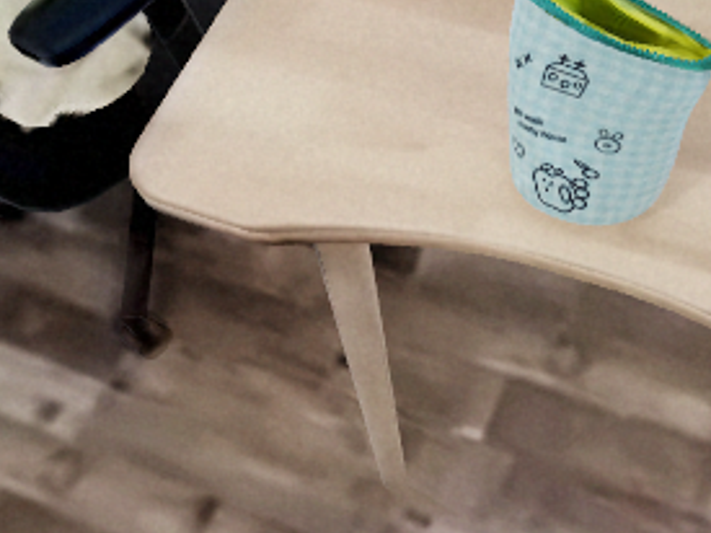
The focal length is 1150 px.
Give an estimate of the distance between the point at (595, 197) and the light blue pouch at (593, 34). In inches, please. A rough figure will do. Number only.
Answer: 6
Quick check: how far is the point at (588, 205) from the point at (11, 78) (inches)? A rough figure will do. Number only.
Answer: 31
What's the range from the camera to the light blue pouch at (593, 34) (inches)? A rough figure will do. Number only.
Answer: 26
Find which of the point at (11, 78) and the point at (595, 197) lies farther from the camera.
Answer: point at (11, 78)
